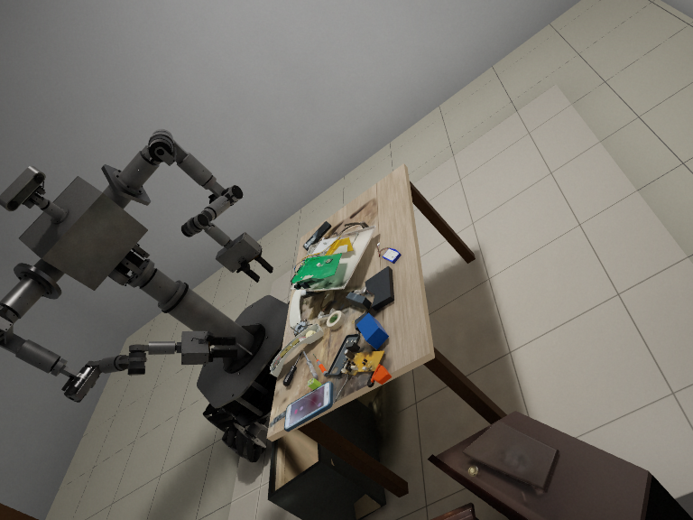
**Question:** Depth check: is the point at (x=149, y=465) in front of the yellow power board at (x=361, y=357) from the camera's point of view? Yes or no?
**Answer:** no

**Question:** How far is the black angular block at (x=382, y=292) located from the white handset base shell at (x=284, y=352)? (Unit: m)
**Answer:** 0.37

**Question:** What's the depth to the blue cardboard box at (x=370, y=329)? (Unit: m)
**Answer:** 1.58

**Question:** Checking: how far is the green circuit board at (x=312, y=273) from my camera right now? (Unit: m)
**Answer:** 1.88

